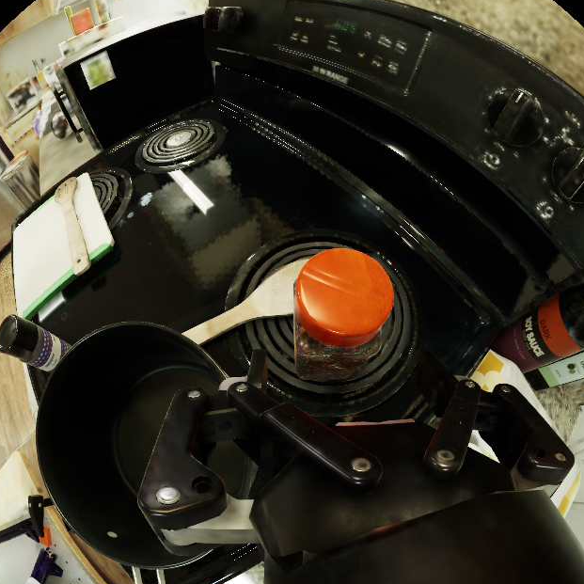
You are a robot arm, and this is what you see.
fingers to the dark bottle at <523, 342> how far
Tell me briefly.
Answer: Close to 11.3 inches.
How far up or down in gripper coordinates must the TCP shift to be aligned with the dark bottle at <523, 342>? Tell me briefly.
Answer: You'd move 1.7 inches down.
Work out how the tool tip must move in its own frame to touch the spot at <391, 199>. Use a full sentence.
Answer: Head 4.5 inches to the right, 4.6 inches up and 9.8 inches forward.
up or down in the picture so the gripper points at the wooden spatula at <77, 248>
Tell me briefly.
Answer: Up in the wrist-cam view.
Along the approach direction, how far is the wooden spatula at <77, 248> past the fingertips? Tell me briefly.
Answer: Looks like 7.6 inches.
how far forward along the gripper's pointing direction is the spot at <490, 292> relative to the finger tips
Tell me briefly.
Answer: 5.9 inches more.
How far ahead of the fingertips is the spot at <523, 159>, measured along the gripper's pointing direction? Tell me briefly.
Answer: 2.4 inches forward.
